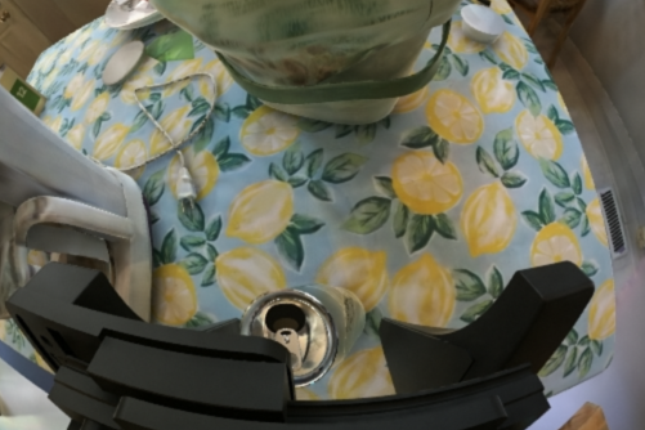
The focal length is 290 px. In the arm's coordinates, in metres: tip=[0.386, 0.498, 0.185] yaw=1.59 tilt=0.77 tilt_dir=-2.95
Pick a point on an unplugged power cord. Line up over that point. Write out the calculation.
Unplugged power cord: pixel (186, 193)
Going straight down, the gripper lands at: (332, 309)
Gap right in the image ≈ -0.170 m
Gap up in the image ≈ 0.125 m
Image right, in the arm's axes = (cos(yaw), sin(yaw)) = (cos(1.59), sin(1.59)) = (-0.019, 1.000)
Image up, in the arm's axes = (-sin(yaw), cos(yaw)) = (-1.000, -0.019)
Move = gap right · image right + gap up · image up = -0.170 · (-0.019, 1.000) + 0.125 · (-1.000, -0.019) = (-0.122, -0.172) m
Target = tip + move = (0.386, 0.498) + (-0.122, -0.172) = (0.264, 0.326) m
Length of the move = √((-0.122)² + (-0.172)²) = 0.211 m
Lined up to begin with (within 0.02 m)? 0.211 ≥ 0.02, so no
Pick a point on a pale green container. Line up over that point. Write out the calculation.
Pale green container: pixel (238, 13)
Going straight down, the gripper lands at: (332, 309)
Gap right in the image ≈ -0.039 m
Gap up in the image ≈ 0.186 m
Image right, in the arm's axes = (cos(yaw), sin(yaw)) = (cos(1.59), sin(1.59)) = (-0.019, 1.000)
Image up, in the arm's axes = (-sin(yaw), cos(yaw)) = (-1.000, -0.019)
Move = gap right · image right + gap up · image up = -0.039 · (-0.019, 1.000) + 0.186 · (-1.000, -0.019) = (-0.185, -0.043) m
Target = tip + move = (0.386, 0.498) + (-0.185, -0.043) = (0.201, 0.455) m
Length of the move = √((-0.185)² + (-0.043)²) = 0.190 m
Lined up to begin with (within 0.02 m)? 0.190 ≥ 0.02, so no
